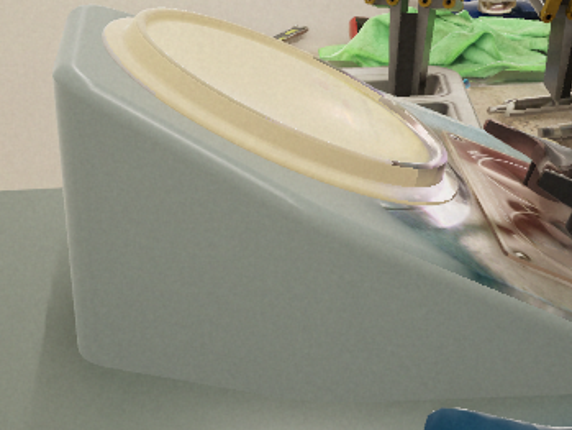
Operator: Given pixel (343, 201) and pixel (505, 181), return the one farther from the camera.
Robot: Pixel (505, 181).
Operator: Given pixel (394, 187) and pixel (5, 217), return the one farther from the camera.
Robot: Pixel (5, 217).
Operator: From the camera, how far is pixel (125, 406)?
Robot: About 0.536 m.
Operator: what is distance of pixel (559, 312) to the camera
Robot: About 0.523 m.
